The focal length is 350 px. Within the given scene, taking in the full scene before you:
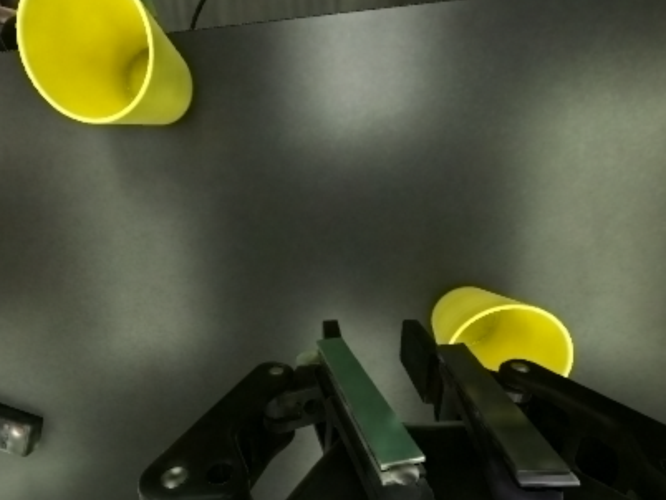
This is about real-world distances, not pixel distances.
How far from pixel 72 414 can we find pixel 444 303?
0.39 m

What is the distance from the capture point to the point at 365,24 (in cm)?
27.7

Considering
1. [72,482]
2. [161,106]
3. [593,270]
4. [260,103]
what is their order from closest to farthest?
[161,106] < [260,103] < [593,270] < [72,482]

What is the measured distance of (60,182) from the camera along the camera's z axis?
29.2cm

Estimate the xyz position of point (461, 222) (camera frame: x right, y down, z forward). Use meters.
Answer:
(0.099, -0.017, 0.299)

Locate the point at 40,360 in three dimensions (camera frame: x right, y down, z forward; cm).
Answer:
(-29.8, 11.4, 31.9)

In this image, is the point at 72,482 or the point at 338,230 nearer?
the point at 338,230

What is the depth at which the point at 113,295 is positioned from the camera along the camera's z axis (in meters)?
0.31

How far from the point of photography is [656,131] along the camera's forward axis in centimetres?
28.9

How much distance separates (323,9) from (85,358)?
0.95 metres

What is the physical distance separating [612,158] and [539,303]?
11.8 centimetres

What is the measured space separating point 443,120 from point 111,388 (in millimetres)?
387

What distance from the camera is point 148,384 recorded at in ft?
1.06

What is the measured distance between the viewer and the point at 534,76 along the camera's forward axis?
0.28 metres

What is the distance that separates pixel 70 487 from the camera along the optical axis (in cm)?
34.4

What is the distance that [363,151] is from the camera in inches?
11.42

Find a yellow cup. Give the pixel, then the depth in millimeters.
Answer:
(85, 57), 240 millimeters
